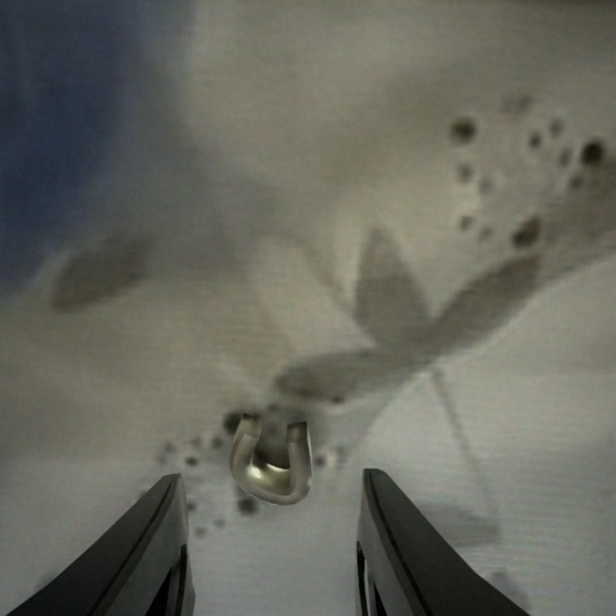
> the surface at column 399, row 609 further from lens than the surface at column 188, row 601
No
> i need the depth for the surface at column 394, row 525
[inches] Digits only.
3.0
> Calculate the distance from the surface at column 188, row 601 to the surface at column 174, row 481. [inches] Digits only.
0.8
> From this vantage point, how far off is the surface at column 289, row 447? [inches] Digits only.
4.1
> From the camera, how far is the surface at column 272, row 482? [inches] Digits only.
4.3
